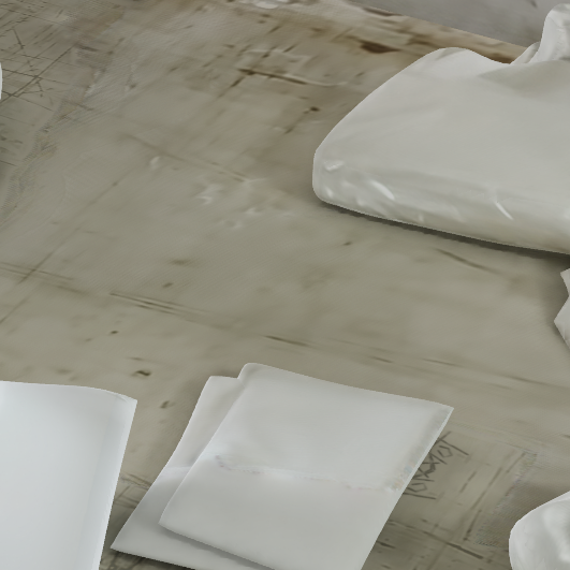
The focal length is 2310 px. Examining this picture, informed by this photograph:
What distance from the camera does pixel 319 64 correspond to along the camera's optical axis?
2894 millimetres

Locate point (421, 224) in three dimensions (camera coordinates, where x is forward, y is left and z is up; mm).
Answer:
(2552, -150, 66)

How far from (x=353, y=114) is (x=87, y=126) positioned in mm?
321

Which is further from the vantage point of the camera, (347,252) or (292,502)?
(347,252)

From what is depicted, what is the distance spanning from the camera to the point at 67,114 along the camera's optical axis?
274.2 cm

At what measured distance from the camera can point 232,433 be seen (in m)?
2.16

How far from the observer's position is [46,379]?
2276mm

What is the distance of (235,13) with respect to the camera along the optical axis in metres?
3.00

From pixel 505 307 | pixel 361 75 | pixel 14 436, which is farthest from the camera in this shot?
pixel 361 75

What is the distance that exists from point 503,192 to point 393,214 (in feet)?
0.44

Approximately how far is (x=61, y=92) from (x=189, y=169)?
23.5 cm

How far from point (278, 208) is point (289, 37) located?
43.7cm

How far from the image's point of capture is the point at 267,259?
98.17 inches

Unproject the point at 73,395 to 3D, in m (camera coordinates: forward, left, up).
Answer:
(2.053, 0.188, -0.098)

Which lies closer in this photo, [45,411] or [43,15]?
[45,411]

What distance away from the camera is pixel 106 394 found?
81.46 inches

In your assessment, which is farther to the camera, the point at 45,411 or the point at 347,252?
the point at 347,252

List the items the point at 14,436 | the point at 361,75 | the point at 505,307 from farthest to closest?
the point at 361,75 → the point at 505,307 → the point at 14,436

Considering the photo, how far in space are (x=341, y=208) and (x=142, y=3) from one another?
1.849ft

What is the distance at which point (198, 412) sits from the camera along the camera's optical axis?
2.21 m

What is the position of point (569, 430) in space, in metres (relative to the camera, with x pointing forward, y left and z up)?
(2.262, -0.276, -0.141)

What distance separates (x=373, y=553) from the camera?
2.08m

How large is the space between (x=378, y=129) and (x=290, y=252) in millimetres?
200
